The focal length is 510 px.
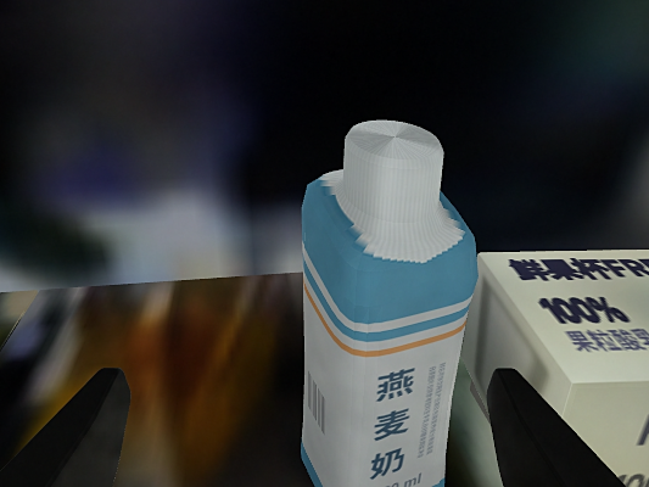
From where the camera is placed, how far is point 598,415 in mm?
138

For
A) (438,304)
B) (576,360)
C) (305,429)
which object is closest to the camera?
(576,360)

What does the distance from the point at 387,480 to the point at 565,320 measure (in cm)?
9.0

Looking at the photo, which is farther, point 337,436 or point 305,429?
point 305,429

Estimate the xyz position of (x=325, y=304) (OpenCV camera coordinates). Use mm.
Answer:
(0, 20, 169)

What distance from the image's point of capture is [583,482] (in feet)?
0.268

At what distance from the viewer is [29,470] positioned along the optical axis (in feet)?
0.269

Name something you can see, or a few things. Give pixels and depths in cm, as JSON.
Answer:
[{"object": "milk container", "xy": [374, 253], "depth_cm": 15.2}]

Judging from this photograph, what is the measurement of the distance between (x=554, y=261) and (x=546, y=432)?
11.6 cm

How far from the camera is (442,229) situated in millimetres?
163

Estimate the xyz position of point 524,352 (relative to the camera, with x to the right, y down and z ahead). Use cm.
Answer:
(6.2, 3.4, 15.9)

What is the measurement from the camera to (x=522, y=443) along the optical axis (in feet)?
0.305

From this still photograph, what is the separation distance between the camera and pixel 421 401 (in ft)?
0.595

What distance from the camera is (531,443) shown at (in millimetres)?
90

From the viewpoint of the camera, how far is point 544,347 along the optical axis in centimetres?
14.7

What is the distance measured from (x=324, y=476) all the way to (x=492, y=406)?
4.62 inches

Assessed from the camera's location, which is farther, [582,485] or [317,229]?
[317,229]

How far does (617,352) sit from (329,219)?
3.57 inches
